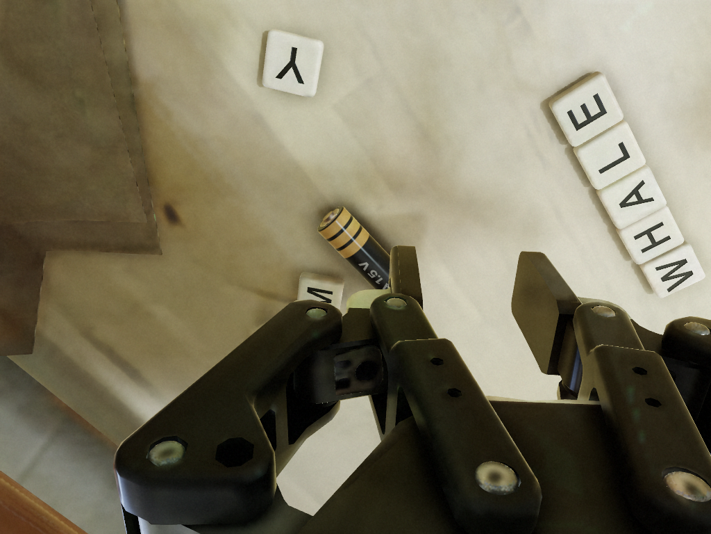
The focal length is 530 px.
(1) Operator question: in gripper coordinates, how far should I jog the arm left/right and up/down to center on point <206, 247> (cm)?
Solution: 10.1 to the left, 1.3 down
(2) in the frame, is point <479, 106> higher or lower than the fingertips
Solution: higher
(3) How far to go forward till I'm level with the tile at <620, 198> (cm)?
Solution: 3.9
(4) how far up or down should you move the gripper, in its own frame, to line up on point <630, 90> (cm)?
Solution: 5.4 up
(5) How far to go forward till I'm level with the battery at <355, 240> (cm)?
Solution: 3.7
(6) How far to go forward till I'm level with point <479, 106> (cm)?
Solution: 4.4
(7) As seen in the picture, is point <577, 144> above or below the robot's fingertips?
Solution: above
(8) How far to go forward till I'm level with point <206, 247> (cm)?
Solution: 5.4
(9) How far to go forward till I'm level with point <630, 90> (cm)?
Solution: 4.1
